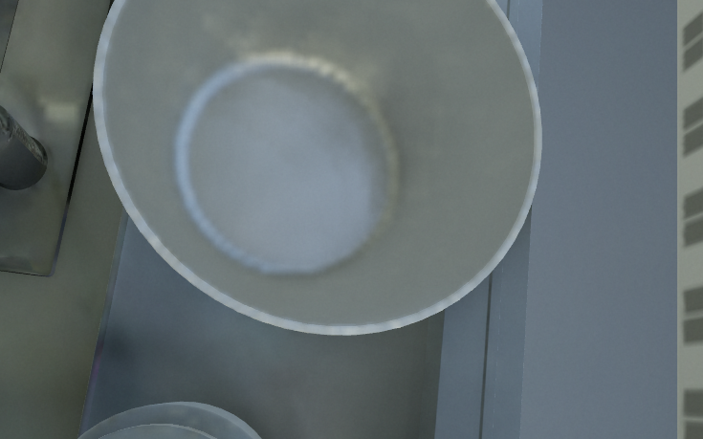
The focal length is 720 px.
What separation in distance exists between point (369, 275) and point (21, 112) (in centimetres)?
36.4

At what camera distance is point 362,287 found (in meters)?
0.373

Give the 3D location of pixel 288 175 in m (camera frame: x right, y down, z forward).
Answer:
(-0.035, -0.024, 0.395)

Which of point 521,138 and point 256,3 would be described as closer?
point 521,138

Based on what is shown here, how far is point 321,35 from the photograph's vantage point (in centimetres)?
40.5

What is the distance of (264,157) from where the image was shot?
1.289 ft

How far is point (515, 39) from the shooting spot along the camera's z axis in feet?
1.129

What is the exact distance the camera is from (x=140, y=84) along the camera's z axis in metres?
0.348

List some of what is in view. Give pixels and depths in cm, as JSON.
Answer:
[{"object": "grey metallic cylinder", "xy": [5, 167], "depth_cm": 52.3}]

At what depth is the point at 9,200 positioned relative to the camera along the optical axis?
1.858ft

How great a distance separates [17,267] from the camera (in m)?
0.556

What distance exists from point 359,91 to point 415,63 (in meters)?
0.038

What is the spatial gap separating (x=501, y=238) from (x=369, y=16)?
0.492ft

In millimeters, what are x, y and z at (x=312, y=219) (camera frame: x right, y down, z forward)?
(-21, 0, 393)

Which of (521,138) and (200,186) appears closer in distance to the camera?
(521,138)

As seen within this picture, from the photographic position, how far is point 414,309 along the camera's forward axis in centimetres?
31.5

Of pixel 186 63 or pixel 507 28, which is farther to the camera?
pixel 186 63

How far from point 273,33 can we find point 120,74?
104 millimetres
